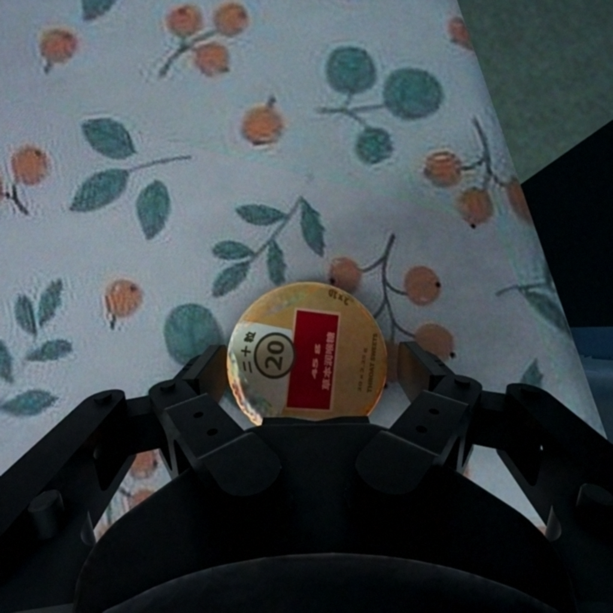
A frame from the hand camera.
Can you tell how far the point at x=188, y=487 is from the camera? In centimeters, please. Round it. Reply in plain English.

Estimated at 6 centimeters.

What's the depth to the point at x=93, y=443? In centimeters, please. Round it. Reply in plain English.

About 8 centimeters from the camera.

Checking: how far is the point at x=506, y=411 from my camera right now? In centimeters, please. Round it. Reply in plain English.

9 centimeters.

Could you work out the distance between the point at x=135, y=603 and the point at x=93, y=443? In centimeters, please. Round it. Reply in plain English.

The distance is about 7 centimeters.

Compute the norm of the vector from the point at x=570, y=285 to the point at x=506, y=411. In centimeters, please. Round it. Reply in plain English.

Around 24 centimeters, point to point.

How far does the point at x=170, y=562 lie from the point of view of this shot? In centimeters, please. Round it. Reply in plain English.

Roughly 5 centimeters from the viewpoint.

